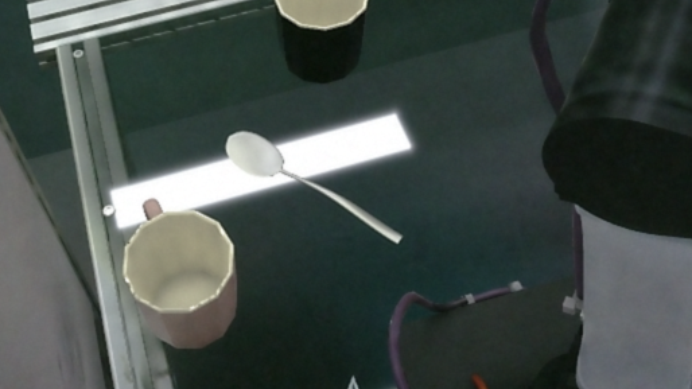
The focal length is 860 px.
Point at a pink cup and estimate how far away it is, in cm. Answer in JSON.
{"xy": [185, 265], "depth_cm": 68.9}
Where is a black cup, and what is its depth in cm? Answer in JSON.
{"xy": [327, 32], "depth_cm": 72.9}
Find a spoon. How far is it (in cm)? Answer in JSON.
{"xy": [244, 155], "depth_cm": 75.7}
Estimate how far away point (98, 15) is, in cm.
88.6
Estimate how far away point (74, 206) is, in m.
1.62
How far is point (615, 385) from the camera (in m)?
0.45
